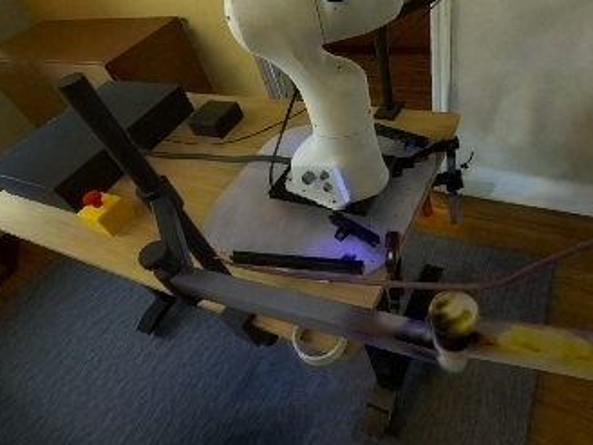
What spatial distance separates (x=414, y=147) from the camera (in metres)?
0.865

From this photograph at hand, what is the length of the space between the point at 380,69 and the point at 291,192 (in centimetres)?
38.8

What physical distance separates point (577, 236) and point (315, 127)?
1.349m

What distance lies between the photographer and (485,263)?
1.436 meters

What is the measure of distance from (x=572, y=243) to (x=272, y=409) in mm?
1340

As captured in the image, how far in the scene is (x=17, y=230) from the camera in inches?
43.69

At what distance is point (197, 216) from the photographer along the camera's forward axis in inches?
36.69

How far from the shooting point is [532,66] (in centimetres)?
119.9

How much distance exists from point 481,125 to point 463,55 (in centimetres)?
28.7

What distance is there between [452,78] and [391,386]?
3.682ft

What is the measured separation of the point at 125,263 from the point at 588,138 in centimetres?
152.1

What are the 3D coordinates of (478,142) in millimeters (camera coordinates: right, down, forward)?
(774, -332, 1499)

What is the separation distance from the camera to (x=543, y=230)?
4.789 feet

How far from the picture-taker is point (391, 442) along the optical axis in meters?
1.109

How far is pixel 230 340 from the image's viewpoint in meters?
1.567

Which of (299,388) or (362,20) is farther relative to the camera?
(299,388)

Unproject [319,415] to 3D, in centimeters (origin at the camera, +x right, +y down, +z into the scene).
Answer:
(9.3, 66.3, 124.3)

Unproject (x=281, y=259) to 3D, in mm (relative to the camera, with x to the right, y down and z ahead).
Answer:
(-18, 73, 723)

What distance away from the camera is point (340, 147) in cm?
67.6
